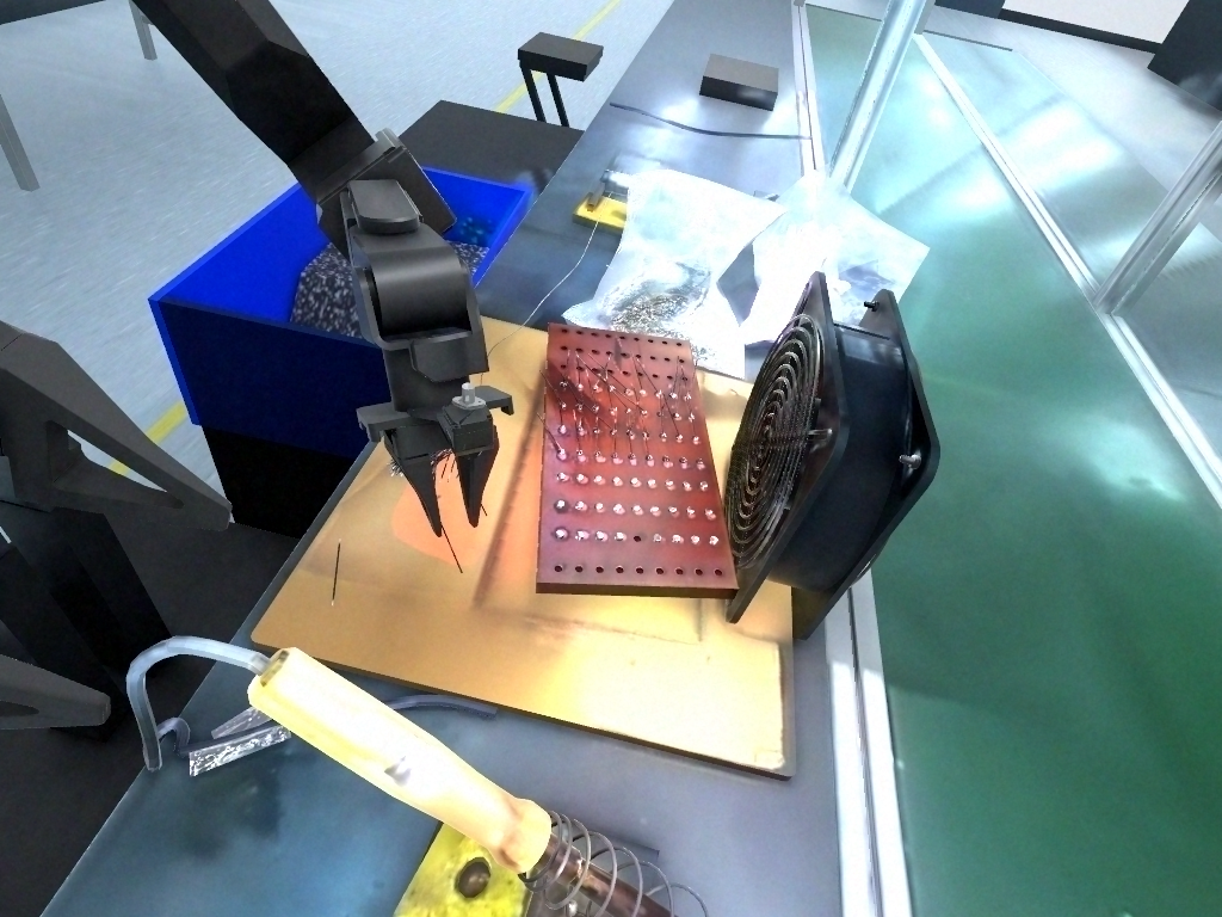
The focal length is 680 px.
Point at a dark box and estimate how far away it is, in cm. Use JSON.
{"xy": [733, 77], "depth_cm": 157.2}
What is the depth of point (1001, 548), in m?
0.652
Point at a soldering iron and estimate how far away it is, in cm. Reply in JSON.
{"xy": [455, 793], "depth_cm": 28.2}
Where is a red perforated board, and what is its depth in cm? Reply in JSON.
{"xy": [645, 447], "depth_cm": 59.3}
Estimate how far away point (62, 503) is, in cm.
24.6
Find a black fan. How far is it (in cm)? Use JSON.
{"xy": [824, 414], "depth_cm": 42.1}
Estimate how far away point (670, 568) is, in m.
0.503
